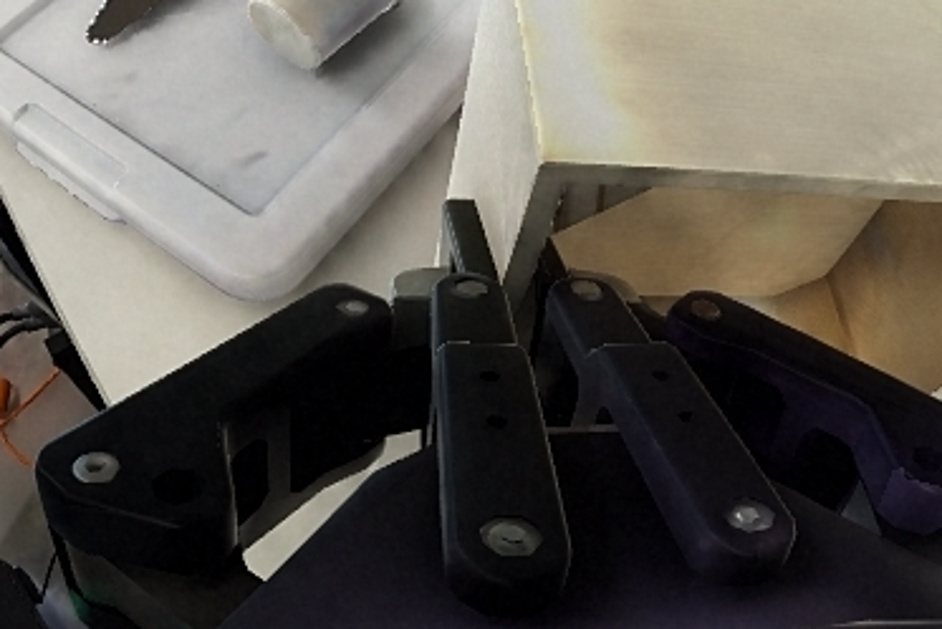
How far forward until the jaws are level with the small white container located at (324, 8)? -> about 0.144 meters
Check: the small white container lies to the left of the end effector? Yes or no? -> yes
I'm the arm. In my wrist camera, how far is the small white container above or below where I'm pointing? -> up 0.025 meters
